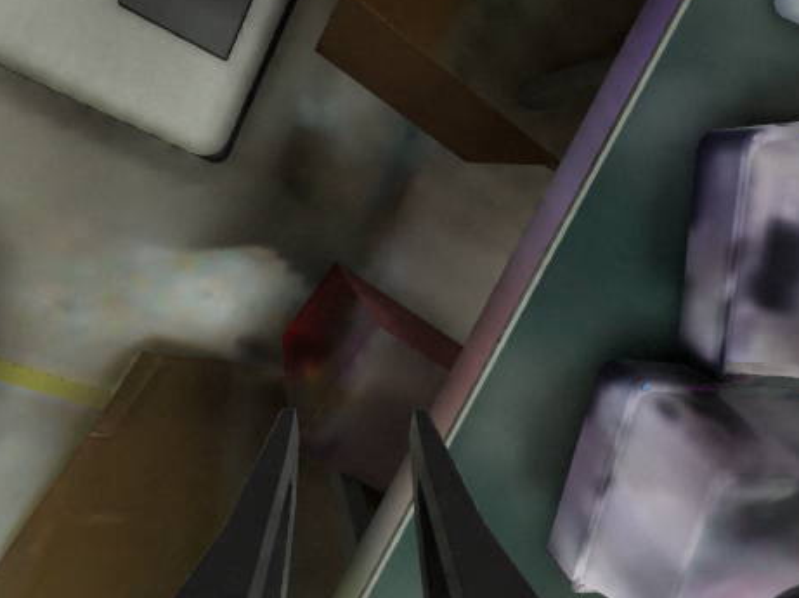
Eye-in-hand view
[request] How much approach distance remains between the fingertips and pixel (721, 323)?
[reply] ~6.4 centimetres.
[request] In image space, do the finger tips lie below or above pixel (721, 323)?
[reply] Below.
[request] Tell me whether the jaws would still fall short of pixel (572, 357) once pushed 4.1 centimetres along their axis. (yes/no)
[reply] Yes.
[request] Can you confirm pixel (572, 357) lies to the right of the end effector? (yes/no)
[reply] Yes.
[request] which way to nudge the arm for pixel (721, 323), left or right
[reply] Right.
